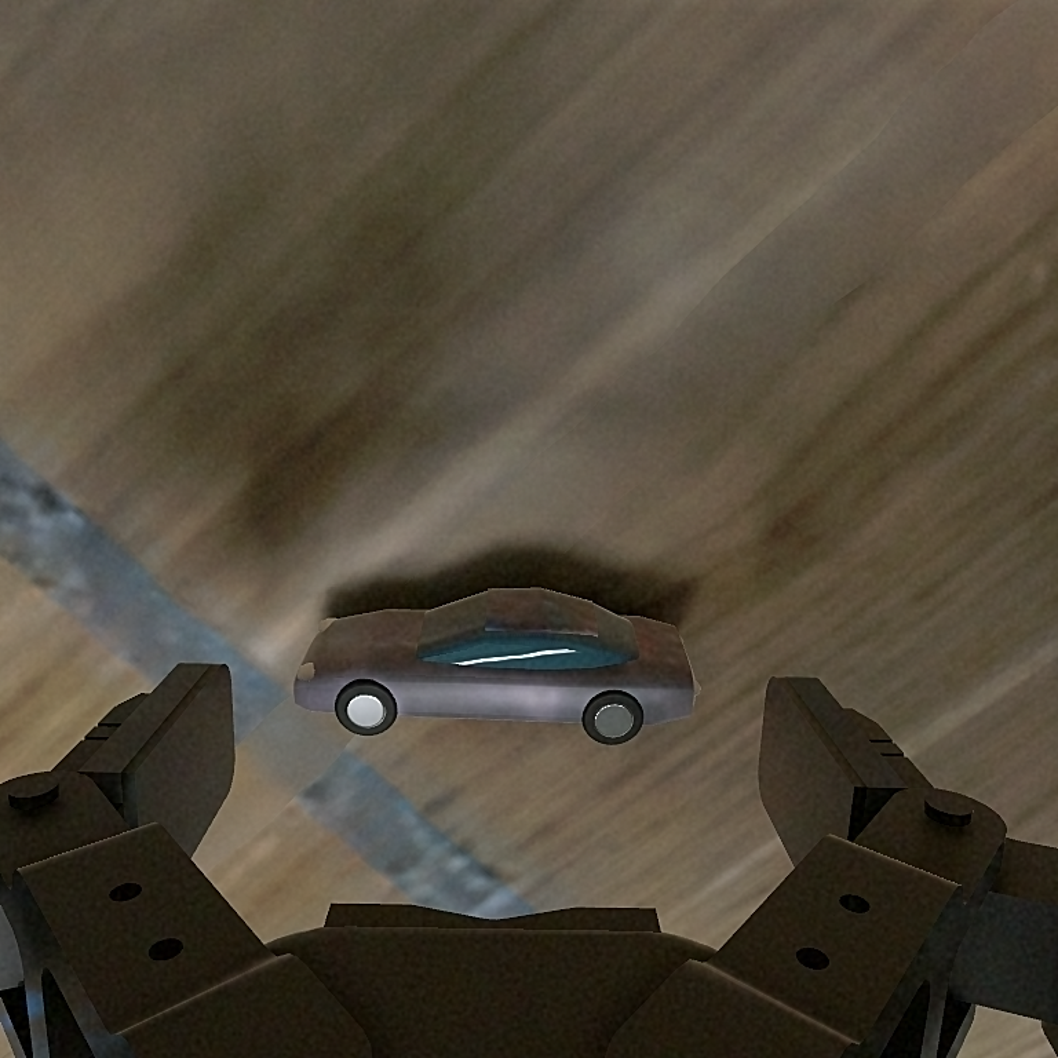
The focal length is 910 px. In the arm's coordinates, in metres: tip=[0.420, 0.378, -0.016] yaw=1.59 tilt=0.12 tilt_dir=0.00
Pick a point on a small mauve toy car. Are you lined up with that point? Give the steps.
Small mauve toy car: at (398, 664)
Where the gripper would land: (500, 692)
Error right in the image ≈ -0.018 m
Error up in the image ≈ 0.003 m
Image right, in the arm's axes = (cos(yaw), sin(yaw)) = (cos(1.59), sin(1.59)) = (-0.019, 1.000)
Image up, in the arm's axes = (-sin(yaw), cos(yaw)) = (-1.000, -0.019)
Move = error right · image right + error up · image up = -0.018 · (-0.019, 1.000) + 0.003 · (-1.000, -0.019) = (-0.003, -0.018) m
New position = tip + move = (0.420, 0.378) + (-0.003, -0.018) = (0.417, 0.360) m
Distance to move = √((-0.003)² + (-0.018)²) = 0.018 m
Lined up (within 0.02 m)? 0.018 < 0.02, so yes
